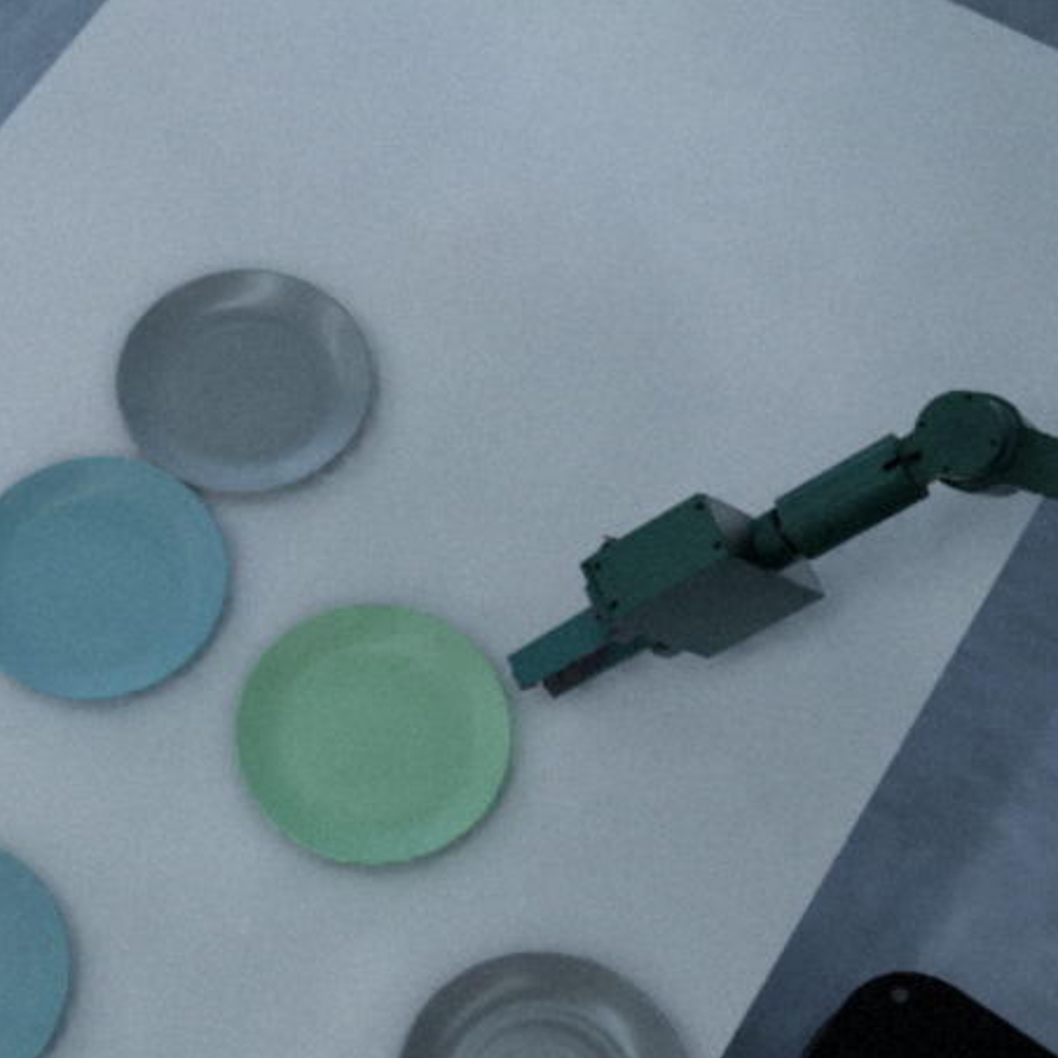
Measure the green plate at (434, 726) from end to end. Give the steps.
Actual size ≈ 18.2 cm
Opposite edges: (234, 734), (512, 734)
Apparent size = 512 − 234 = 278 px
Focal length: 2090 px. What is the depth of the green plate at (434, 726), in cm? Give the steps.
Distance from the camera = focal length × actual size ÷ apparent size = 2090 × 18.2 ÷ 278 = 136.8 cm
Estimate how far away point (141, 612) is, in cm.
142.3
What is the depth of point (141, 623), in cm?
141.9
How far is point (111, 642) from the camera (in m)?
1.415
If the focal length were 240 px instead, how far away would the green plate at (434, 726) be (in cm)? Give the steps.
Distance from the camera = focal length × actual size ÷ apparent size = 240 × 18.2 ÷ 278 = 15.7 cm
